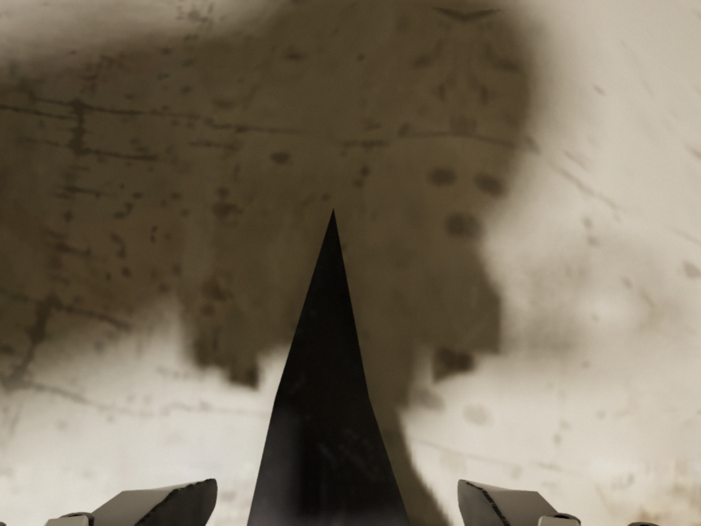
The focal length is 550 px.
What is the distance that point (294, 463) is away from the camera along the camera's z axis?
0.566 feet

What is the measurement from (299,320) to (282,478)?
5.1 cm

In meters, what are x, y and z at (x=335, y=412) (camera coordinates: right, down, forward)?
(-0.005, 0.048, 0.178)

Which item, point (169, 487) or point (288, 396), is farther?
point (288, 396)

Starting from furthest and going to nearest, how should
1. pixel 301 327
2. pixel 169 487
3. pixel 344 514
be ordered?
pixel 301 327 → pixel 344 514 → pixel 169 487

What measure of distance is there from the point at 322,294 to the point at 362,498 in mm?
67

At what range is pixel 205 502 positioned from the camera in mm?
149

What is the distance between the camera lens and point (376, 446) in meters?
0.178

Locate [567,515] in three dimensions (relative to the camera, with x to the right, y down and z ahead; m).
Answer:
(0.038, 0.044, 0.095)

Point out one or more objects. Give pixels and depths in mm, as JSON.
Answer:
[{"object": "dark grey panel", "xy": [317, 427], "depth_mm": 174}]

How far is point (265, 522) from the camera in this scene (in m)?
0.170

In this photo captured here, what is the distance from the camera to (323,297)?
0.195 metres

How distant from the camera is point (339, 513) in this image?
6.64 inches

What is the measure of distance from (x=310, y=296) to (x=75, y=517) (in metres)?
0.114

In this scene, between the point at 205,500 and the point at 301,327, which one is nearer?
the point at 205,500

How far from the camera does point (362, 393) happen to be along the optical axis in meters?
0.184

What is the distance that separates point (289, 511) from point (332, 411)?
32mm

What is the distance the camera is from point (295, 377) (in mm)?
184
